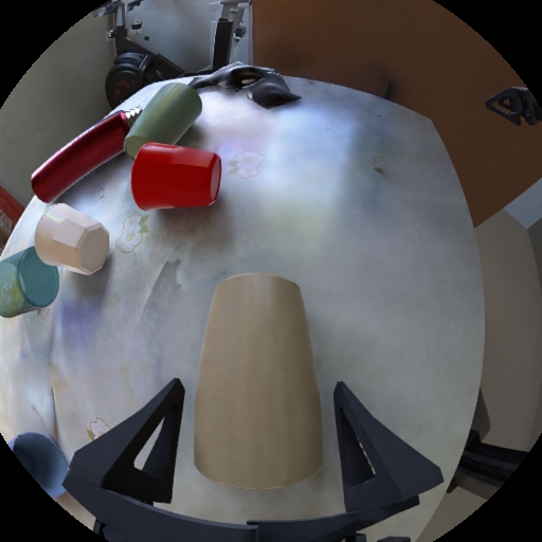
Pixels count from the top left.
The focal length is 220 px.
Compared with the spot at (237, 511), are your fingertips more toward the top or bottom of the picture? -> Top.
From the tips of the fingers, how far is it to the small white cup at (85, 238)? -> Approximately 6.8 inches.
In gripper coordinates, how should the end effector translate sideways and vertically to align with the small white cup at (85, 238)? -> Left: 5.7 inches, then up: 2.9 inches.
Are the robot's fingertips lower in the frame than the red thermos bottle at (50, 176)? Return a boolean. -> True.
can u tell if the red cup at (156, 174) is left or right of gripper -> Left.
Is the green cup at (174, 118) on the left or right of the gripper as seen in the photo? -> Left.
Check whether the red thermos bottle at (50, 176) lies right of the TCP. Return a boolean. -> False
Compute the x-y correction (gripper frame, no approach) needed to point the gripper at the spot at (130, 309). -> Left: 4.3 inches, then up: 0.4 inches.
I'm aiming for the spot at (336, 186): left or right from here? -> Right.
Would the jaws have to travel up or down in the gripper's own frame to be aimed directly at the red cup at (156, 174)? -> Up.
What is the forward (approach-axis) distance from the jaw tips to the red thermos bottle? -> Approximately 5.6 inches.
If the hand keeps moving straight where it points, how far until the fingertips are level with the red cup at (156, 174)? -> Approximately 3.6 inches.
